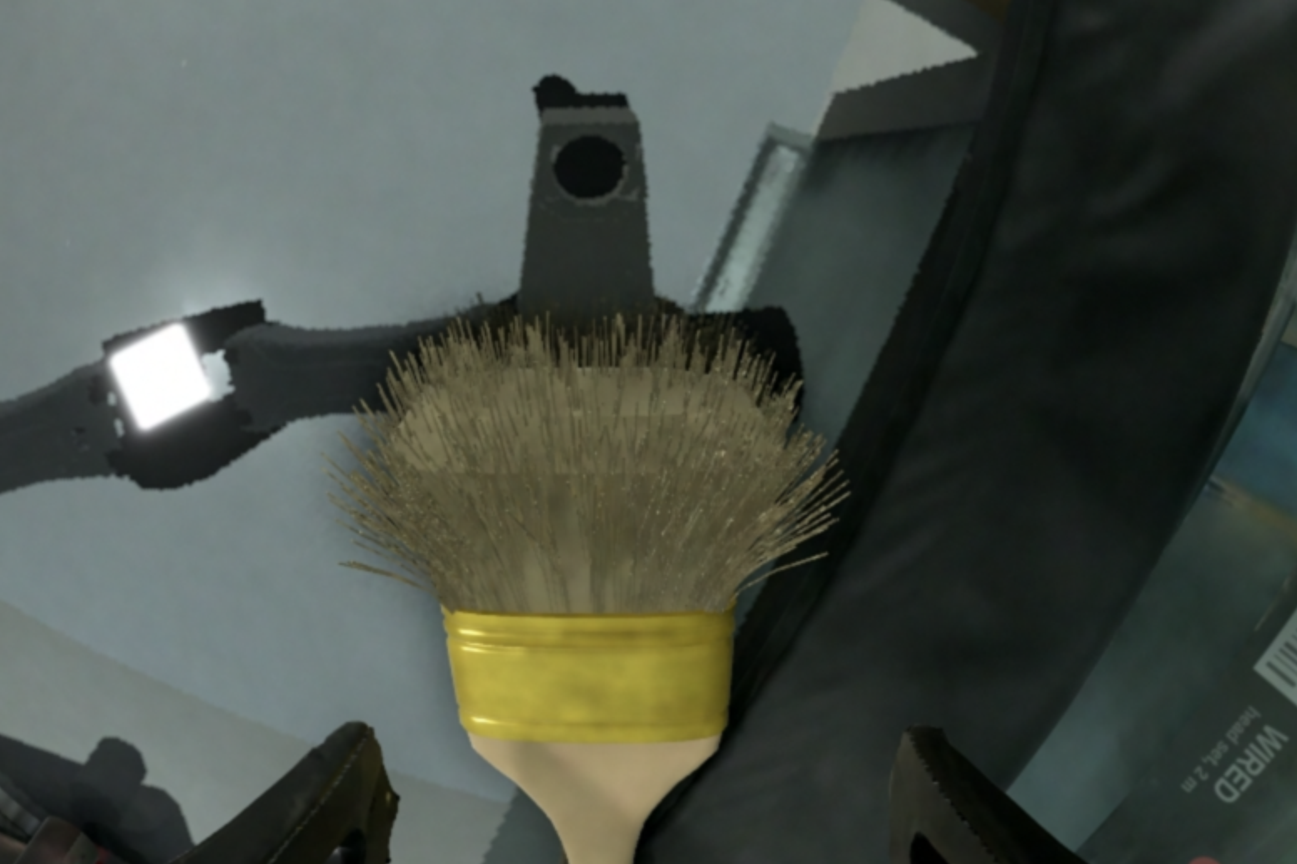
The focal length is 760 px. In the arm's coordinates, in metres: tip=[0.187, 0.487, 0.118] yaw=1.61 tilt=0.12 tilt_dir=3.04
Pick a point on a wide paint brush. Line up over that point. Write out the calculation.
Wide paint brush: pixel (634, 607)
Where the gripper would land: (637, 650)
Error right in the image ≈ -0.001 m
Error up in the image ≈ 0.008 m
Image right, in the arm's axes = (cos(yaw), sin(yaw)) = (cos(1.61), sin(1.61)) = (-0.039, 0.999)
Image up, in the arm's axes = (-sin(yaw), cos(yaw)) = (-0.999, -0.039)
Move = error right × image right + error up × image up = -0.001 × (-0.039, 0.999) + 0.008 × (-0.999, -0.039) = (-0.008, -0.001) m
Goal = tip + move = (0.187, 0.487) + (-0.008, -0.001) = (0.179, 0.486) m
Length of the move = √((-0.008)² + (-0.001)²) = 0.008 m
Lined up before moving (within 0.02 m)? 0.008 < 0.02, so yes
